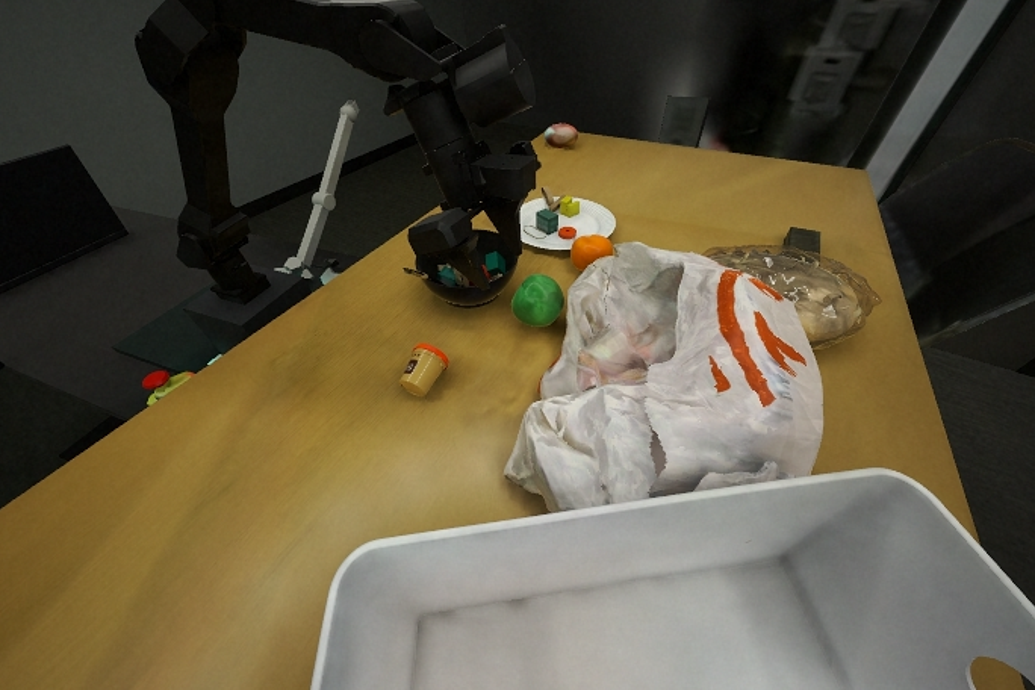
Q: Teleop here, how wide is the green toy fruit at 542,294 so I can set the jaws? (in mm)
A: 69
Q: Say how far the green toy fruit at 542,294 is from the play dough tub at 416,376. (in mm)
A: 206
